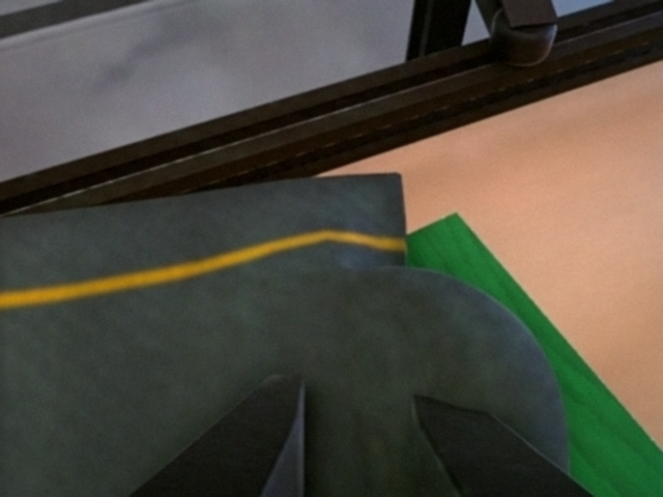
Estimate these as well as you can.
Is the surface at (348, 390) nearer to the camera than the surface at (393, 228), or the other way round?
The surface at (348, 390)
Which is nearest the camera out of the surface at (98, 299) and the surface at (652, 23)?
The surface at (98, 299)
What distance is the surface at (462, 296) from the camera at? Give it in centimetres.
9cm
Depth difference? the surface at (613, 99) vs. the surface at (357, 350). Give it in centimetres.
19cm
